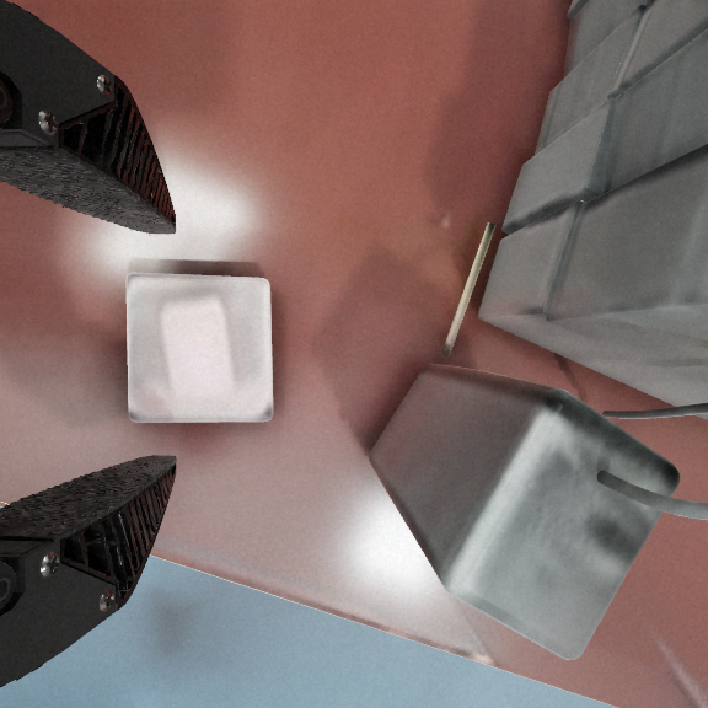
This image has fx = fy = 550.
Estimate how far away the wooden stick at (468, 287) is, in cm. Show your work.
Real size: about 6.2 cm
Edge pixels: (445, 354), (492, 223)
Size in the image = sqrt((492 - 445)^2 + (354 - 223)^2) = 139 px
Depth = focal length * real size / size in the image = 550 * 6.2 / 139 = 24.5 cm
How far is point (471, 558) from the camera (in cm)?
11.9
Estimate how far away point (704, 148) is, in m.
0.126
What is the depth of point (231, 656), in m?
0.973
